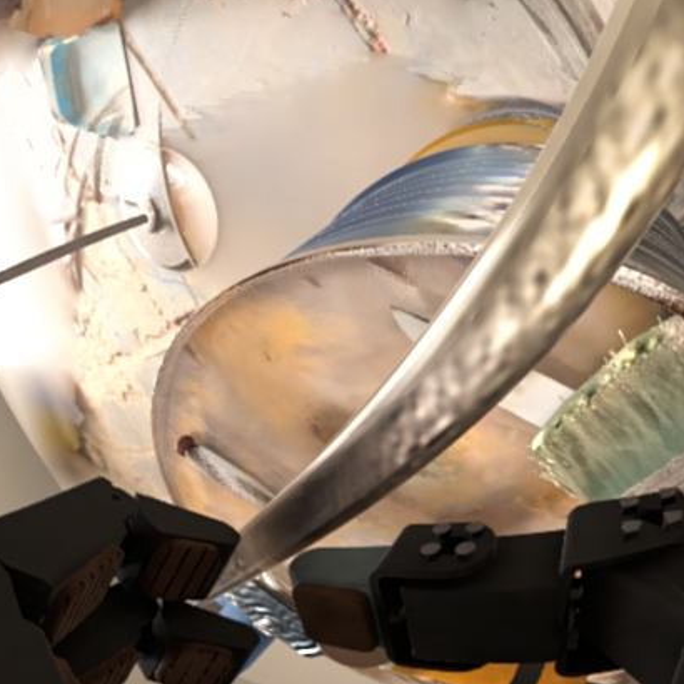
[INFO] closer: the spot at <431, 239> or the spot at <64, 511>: the spot at <64, 511>
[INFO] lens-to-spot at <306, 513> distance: 8 cm
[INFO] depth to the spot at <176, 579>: 9 cm
